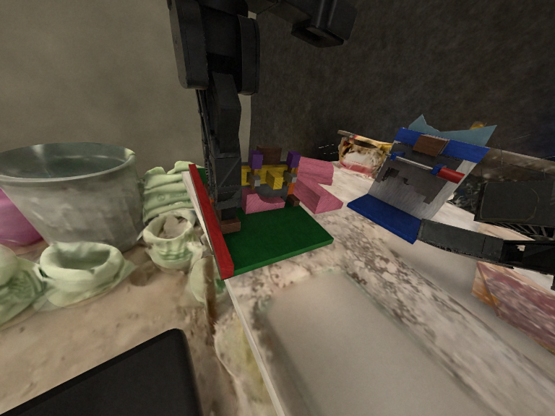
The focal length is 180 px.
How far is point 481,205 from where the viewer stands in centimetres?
11.0

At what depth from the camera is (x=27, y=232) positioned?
2.886 feet

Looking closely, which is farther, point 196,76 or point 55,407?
point 55,407

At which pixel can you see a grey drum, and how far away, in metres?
(73, 189), 0.742 metres

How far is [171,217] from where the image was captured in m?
1.03

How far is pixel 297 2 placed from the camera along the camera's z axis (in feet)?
0.46

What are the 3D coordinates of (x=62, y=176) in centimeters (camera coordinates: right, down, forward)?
(-122.3, -17.9, 99.9)

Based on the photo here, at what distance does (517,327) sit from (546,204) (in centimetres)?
21.3

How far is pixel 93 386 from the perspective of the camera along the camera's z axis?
0.46m

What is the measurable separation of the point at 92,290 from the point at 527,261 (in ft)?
4.28

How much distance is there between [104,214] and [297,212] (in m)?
1.05

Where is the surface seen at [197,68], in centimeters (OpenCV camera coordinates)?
(-5.3, -9.3, 11.7)

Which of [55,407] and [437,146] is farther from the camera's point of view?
[55,407]

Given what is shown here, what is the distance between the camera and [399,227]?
12.60 inches

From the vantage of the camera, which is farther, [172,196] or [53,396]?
[172,196]

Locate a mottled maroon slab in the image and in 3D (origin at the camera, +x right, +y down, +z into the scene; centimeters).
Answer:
(525, 302), at (31.6, 12.1, 22.4)

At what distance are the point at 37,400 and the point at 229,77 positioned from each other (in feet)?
2.80

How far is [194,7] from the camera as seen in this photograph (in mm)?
106

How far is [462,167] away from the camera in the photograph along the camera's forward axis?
297 mm

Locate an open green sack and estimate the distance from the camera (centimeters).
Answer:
(186, 249), 97.0 centimeters

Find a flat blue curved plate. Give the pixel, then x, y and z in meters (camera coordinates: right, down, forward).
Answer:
[472, 136], at (0.316, -0.116, 0.283)

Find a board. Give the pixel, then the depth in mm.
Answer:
(249, 252), 215 mm
